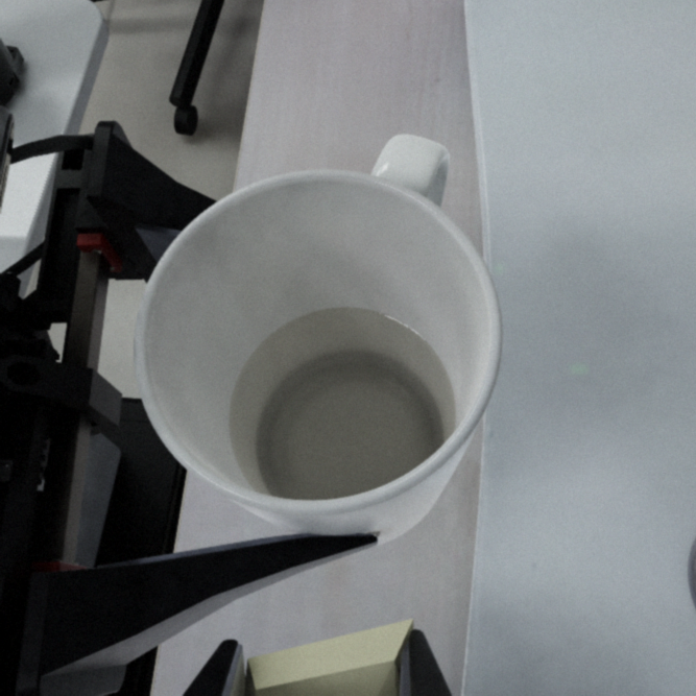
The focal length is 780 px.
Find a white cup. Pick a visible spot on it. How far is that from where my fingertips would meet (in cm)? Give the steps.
Where the fingertips would meet: pixel (328, 686), depth ≈ 9.9 cm
White cup: pixel (265, 358), depth ≈ 24.9 cm
Ahead = object depth - fingertip depth = 24.9 - 9.9 = 15.0 cm
Right of the fingertips ≈ -3.4 cm
Down from the fingertips ≈ -3.0 cm
Straight-line distance = √(ahead² + right² + down²) = √(15.0² + (-3.4)² + (-3.0)²) = 15.7 cm
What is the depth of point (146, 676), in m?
0.949
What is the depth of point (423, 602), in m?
0.405
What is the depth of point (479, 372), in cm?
18.8
